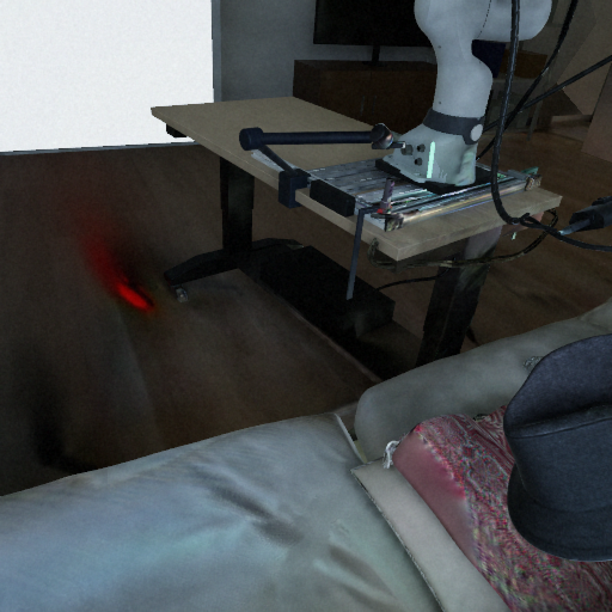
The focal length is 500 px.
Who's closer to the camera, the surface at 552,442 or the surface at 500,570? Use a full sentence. Comparing the surface at 552,442 and the surface at 500,570, the smaller distance from the camera belongs to the surface at 552,442.
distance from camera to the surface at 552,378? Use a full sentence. Along the camera's viewing axis, the surface at 552,378 is 55.6 cm out.
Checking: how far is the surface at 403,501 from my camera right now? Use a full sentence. The range from the camera to the surface at 403,501 is 82.0 cm.
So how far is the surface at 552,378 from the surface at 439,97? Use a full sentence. A string stretched from the surface at 552,378 to the surface at 439,97 would measure 71.2 cm.
